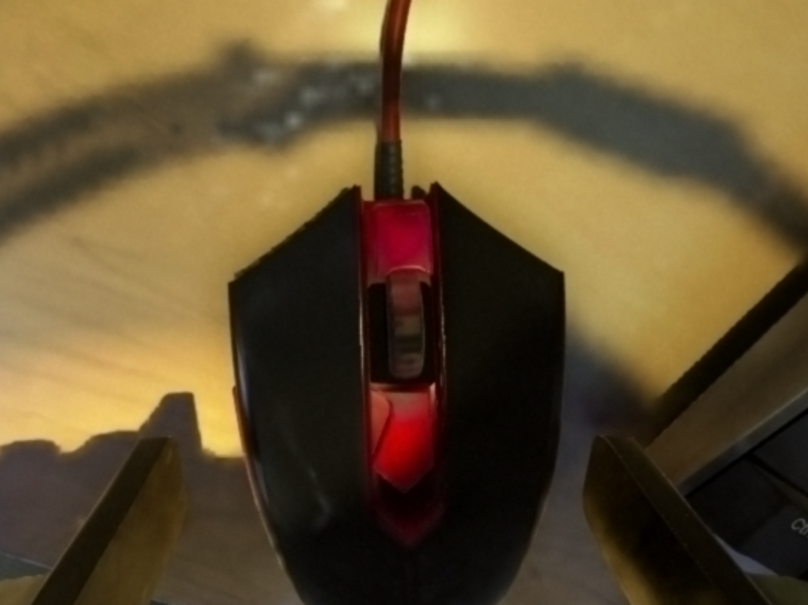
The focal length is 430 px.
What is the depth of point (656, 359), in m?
0.110
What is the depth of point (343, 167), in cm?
9.4
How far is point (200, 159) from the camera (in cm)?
9.3
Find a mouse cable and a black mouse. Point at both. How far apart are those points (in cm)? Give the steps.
Mouse cable: pixel (391, 79), depth ≈ 8.0 cm
Black mouse: pixel (425, 452), depth ≈ 7.6 cm
Offset across the image ≈ 6.8 cm
Depth offset = 8.0 − 7.6 = 0.4 cm
Total distance = √(offset across the image² + depth offset²) = √(6.8² + 0.4²) = 6.8 cm
